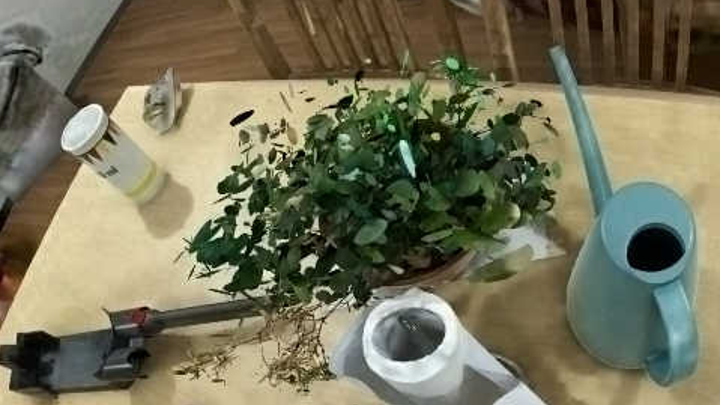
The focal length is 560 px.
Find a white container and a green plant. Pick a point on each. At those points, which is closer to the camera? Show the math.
White container: at (102, 134), depth ~ 80.6 cm
Green plant: at (420, 178), depth ~ 50.6 cm
Compare the depths: 50.6 < 80.6
Answer: green plant
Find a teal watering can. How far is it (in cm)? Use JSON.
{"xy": [651, 240], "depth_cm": 55.2}
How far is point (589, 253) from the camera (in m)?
0.46
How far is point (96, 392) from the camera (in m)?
0.76
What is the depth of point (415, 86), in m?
0.68
